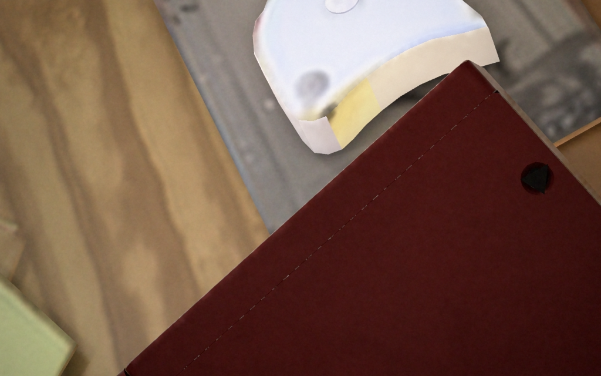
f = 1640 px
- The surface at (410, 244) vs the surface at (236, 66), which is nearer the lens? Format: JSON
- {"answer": "surface at (410, 244)"}
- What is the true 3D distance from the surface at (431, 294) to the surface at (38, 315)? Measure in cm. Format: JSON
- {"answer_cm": 22.4}
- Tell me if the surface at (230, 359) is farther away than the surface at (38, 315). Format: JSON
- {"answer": false}
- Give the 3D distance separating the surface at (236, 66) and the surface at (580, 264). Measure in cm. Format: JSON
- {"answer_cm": 25.3}
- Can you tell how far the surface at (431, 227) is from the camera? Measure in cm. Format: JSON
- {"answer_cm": 23.0}
